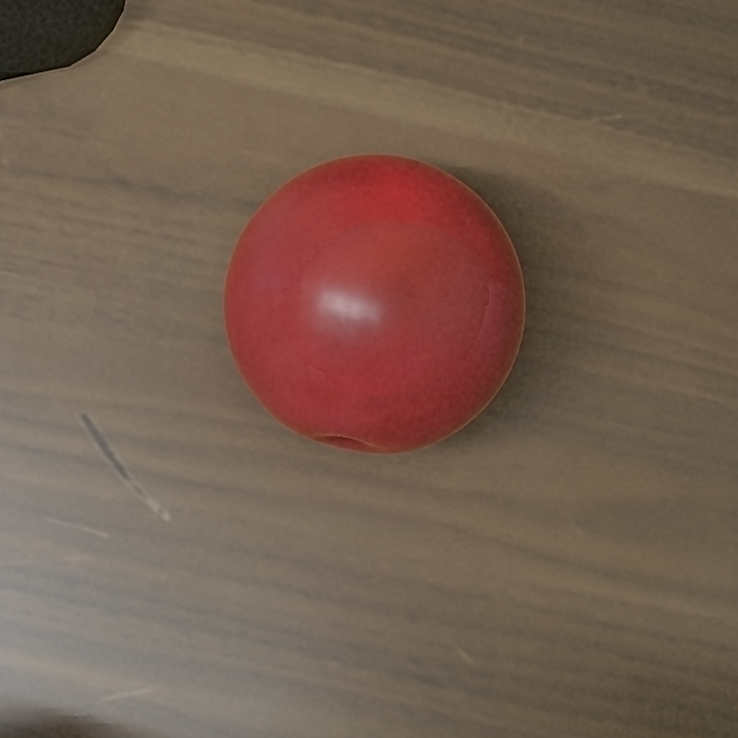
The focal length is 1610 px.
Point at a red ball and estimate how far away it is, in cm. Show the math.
Pixel: (323, 297)
Endpoints: (224, 304), (525, 304)
Size in the image = 525 - 224 = 301 px
Actual size: about 7.5 cm
Distance from the camera = focal length * actual size / size in the image = 1610 * 7.5 / 301 = 40.1 cm
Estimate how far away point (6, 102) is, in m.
0.46
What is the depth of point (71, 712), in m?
0.44
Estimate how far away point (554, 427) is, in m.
0.45
